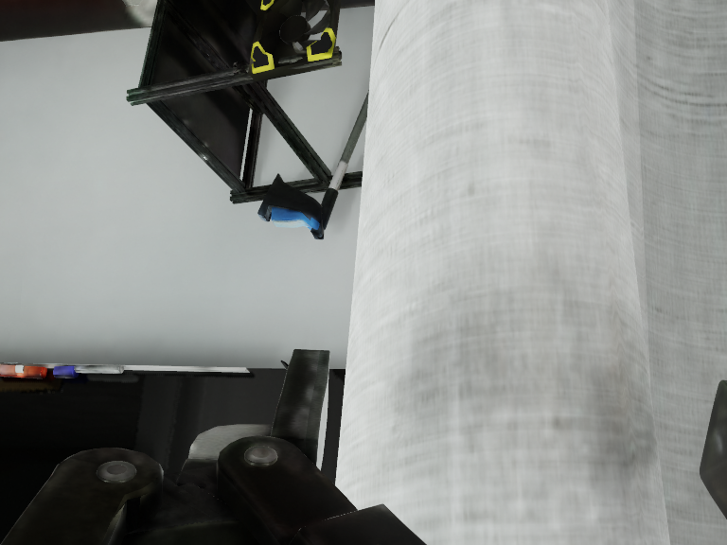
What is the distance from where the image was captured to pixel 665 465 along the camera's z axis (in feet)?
0.771

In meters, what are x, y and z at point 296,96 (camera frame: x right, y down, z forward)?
(-0.138, -0.364, 1.748)

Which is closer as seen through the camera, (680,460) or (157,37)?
(680,460)

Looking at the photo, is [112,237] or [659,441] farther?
[112,237]

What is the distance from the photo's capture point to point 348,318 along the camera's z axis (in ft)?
4.923

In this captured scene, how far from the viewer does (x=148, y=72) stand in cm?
136.9

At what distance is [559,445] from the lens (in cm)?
15.4

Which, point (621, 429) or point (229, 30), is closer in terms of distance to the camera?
point (621, 429)

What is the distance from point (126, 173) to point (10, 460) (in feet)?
2.027

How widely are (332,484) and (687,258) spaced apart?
0.191 m

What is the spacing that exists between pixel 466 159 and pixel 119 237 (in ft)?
5.227

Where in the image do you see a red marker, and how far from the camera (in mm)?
(19, 369), 1512 mm

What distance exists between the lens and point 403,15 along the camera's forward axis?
220mm

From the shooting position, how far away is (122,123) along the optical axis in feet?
5.990

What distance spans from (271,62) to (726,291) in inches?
43.06

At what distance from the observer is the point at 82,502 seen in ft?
0.334

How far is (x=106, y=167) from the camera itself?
5.847ft

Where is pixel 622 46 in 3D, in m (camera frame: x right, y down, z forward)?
(0.086, -0.075, 0.281)
